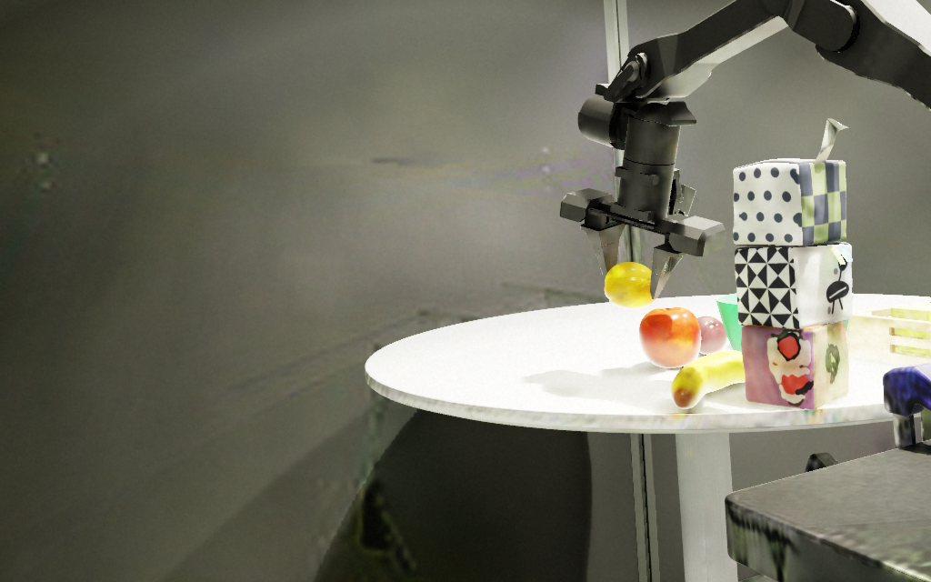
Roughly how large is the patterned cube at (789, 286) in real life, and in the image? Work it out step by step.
Real span ≈ 10.8 cm
Opposite edges: (737, 290), (851, 283)
Span in pixels = √((851 - 737)² + (290 - 283)²) = 114 px
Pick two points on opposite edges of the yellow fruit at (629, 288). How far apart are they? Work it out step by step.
Real span ≈ 5.5 cm
Opposite edges: (623, 262), (634, 309)
Span in pixels = √((634 - 623)² + (309 - 262)²) = 48 px
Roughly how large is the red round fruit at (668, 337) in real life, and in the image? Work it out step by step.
Real span ≈ 7.5 cm
Opposite edges: (639, 337), (700, 337)
Span in pixels = 700 - 639 = 61 px
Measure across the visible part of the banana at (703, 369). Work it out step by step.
Real span ≈ 3.8 cm
Opposite edges: (698, 358), (714, 391)
Span in pixels = √((714 - 698)² + (391 - 358)²) = 37 px
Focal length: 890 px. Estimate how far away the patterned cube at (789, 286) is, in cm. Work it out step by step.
Distance from the camera = focal length × real span / span in pixels = 890 × 10.8 / 114 = 84.3 cm
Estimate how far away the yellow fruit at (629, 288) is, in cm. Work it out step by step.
Distance from the camera = focal length × real span / span in pixels = 890 × 5.5 / 48 = 102.0 cm
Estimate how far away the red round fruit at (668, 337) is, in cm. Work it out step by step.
Distance from the camera = focal length × real span / span in pixels = 890 × 7.5 / 61 = 109.4 cm
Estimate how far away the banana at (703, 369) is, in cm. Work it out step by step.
Distance from the camera = focal length × real span / span in pixels = 890 × 3.8 / 37 = 91.4 cm
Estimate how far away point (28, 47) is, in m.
1.427
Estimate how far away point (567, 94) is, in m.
1.891
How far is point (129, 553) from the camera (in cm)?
153.7
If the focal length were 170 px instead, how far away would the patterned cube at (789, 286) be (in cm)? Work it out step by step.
Distance from the camera = focal length × real span / span in pixels = 170 × 10.8 / 114 = 16.1 cm
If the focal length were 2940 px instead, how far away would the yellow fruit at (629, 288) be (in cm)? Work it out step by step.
Distance from the camera = focal length × real span / span in pixels = 2940 × 5.5 / 48 = 336.9 cm
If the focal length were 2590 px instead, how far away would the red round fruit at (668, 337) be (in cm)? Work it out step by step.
Distance from the camera = focal length × real span / span in pixels = 2590 × 7.5 / 61 = 318.4 cm
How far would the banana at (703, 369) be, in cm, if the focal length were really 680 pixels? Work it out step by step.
Distance from the camera = focal length × real span / span in pixels = 680 × 3.8 / 37 = 69.8 cm
